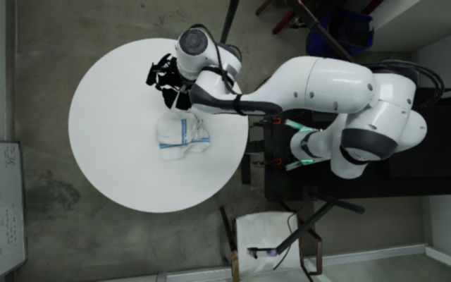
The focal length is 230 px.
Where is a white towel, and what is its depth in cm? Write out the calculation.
Pixel: (180, 132)
Edge pixels: (157, 139), (204, 127)
Size in pixels = √((204 - 157)² + (139 - 127)²) = 49 px
Actual size ≈ 24.2 cm
Depth = focal length × actual size / size in pixels = 230 × 24.2 / 49 = 113.6 cm
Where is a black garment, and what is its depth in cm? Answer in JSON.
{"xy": [170, 95], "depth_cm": 96.2}
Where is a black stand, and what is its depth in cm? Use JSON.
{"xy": [225, 29], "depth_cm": 83.5}
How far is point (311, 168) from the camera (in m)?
1.157
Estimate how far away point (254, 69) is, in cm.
200.9
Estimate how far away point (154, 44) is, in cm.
120.2
